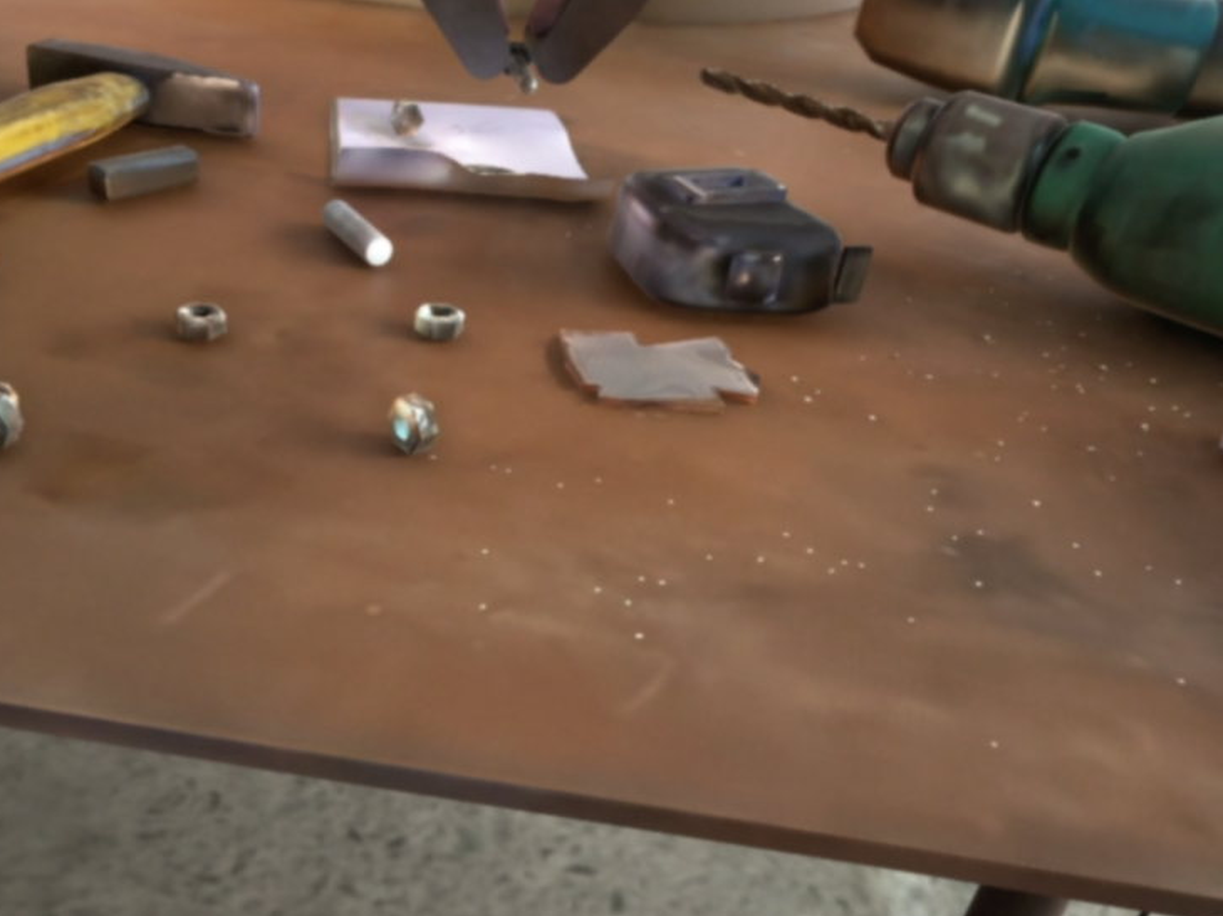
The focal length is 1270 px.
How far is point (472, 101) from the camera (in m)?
0.606
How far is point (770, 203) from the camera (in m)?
0.424
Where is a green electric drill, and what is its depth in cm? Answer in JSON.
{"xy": [1136, 197], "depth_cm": 40.9}
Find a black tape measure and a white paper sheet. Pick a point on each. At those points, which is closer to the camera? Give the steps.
Black tape measure: pixel (695, 227), depth ≈ 40.2 cm
White paper sheet: pixel (517, 160), depth ≈ 53.4 cm
Compare the depths: 40.2 < 53.4
Closer: black tape measure
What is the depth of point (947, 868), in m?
0.230
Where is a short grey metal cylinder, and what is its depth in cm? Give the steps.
Position in the image: (141, 178)
Edge pixels: (89, 183), (197, 162)
Apparent span = √((197 − 89)² + (183 − 162)²) = 110 px
Real span ≈ 4.2 cm
Depth = focal length × real span ÷ apparent span = 1270 × 4.2 ÷ 110 = 48.5 cm
